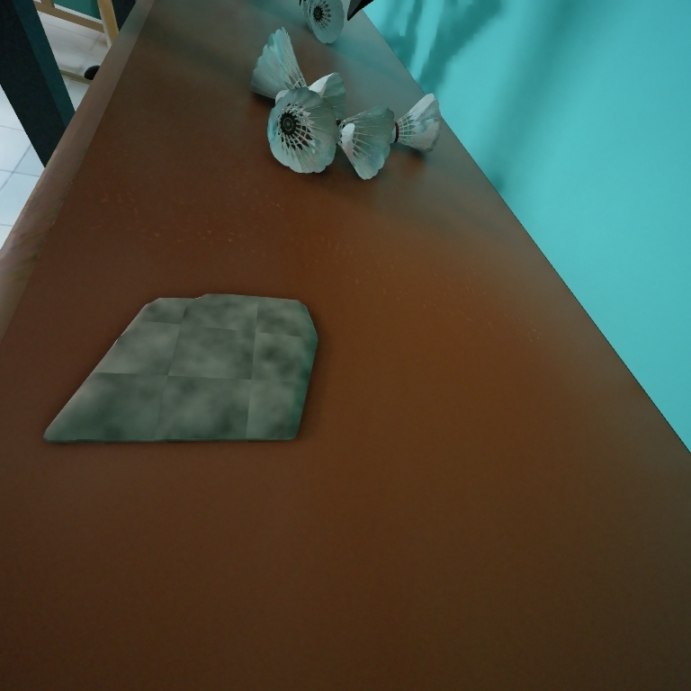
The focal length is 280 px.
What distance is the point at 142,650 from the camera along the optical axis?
0.304 feet

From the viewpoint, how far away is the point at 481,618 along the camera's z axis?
130 mm

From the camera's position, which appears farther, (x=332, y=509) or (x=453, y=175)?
(x=453, y=175)

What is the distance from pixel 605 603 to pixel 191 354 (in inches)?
10.30

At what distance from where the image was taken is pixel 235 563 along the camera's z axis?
11.1cm

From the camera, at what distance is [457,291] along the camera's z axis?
259mm

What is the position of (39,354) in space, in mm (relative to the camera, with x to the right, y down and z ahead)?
(-138, 4, 125)

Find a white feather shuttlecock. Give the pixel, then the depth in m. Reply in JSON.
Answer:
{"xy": [335, 19], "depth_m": 0.533}

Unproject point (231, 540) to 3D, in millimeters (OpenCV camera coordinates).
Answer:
(-47, 80, 115)

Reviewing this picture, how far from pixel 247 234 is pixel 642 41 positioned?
0.439m

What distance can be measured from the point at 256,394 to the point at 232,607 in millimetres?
83

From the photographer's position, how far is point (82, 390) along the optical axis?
0.395 ft

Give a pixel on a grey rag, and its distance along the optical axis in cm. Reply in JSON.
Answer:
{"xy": [236, 366], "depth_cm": 14.7}

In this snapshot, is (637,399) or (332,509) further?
(637,399)

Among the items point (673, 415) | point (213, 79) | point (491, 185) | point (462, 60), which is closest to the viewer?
point (673, 415)

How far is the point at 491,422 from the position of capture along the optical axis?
192mm

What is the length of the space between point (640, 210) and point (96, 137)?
49.0 cm

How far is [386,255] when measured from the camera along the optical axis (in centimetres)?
25.1

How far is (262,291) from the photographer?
0.184 meters
